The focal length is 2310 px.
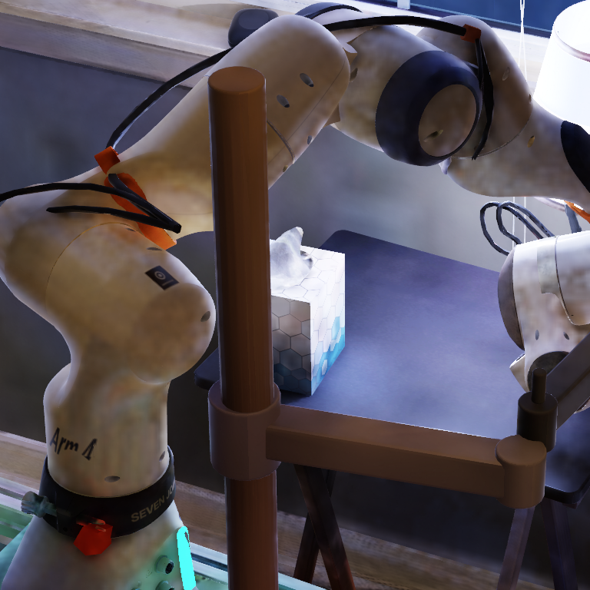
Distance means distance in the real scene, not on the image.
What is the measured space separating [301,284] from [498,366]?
0.853 ft

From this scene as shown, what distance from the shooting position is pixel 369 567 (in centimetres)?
331.2

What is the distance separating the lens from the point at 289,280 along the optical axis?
2.589 meters

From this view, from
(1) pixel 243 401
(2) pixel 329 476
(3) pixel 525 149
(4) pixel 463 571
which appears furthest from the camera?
(4) pixel 463 571

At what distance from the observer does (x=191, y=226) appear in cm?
202.9

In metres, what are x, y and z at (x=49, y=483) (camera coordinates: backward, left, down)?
(-2.083, 0.221, 0.170)

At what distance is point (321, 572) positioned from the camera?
3.343 meters

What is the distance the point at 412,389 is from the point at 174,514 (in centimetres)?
57.0

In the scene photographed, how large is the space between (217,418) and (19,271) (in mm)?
417

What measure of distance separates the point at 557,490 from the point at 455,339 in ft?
0.983

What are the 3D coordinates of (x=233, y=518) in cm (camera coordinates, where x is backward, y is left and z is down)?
(-168.7, 4.5, 16.3)

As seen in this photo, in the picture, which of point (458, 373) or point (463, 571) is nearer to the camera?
point (458, 373)

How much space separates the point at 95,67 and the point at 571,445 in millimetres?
919

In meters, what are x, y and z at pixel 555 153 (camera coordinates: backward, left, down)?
(-2.221, -0.251, -0.136)

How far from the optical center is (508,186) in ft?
7.304

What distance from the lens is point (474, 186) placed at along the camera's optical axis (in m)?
2.230

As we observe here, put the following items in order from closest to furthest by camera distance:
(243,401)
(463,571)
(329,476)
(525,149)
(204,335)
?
(243,401), (204,335), (525,149), (329,476), (463,571)

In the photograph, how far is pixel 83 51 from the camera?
3050 millimetres

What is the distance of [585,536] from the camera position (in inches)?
123.34

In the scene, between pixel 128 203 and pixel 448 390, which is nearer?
pixel 128 203

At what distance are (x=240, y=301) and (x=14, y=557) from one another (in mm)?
611

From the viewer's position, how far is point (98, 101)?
3.108 meters

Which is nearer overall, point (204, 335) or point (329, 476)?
point (204, 335)
